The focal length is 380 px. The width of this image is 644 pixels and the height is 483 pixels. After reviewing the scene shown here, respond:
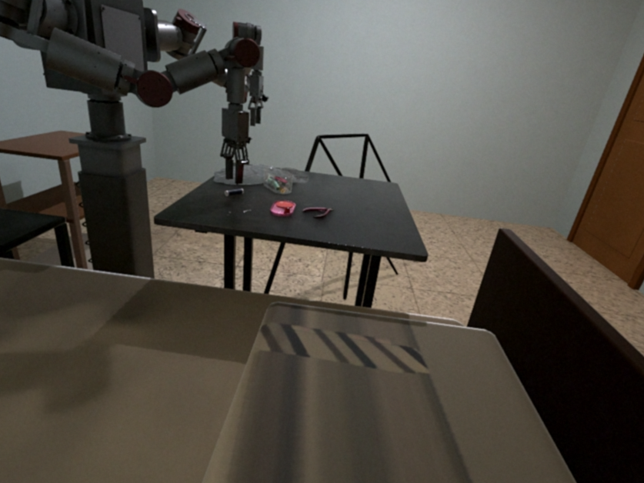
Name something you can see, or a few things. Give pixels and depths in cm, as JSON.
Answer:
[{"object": "clear plastic box", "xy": [288, 176], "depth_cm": 130.8}]

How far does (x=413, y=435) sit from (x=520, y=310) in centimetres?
43.1

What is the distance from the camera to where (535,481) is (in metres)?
0.555

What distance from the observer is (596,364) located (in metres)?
0.606

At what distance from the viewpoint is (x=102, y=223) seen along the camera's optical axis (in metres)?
1.296

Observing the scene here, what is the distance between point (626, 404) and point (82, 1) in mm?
1366

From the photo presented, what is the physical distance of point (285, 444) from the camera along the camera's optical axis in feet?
1.849

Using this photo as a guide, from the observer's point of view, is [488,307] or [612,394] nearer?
[612,394]

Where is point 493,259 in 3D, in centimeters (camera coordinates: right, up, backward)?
(47.3, -5.1, -104.4)

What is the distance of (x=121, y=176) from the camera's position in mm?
1241

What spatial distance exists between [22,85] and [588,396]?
300.2 cm

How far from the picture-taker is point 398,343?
2.693 ft

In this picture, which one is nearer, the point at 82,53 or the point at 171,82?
the point at 82,53

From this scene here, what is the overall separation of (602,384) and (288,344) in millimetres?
543

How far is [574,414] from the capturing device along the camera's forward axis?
640mm

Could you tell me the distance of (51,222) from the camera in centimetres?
161.6

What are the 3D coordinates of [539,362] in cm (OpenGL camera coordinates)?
(44.0, -24.6, -76.1)

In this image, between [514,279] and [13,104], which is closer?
[514,279]
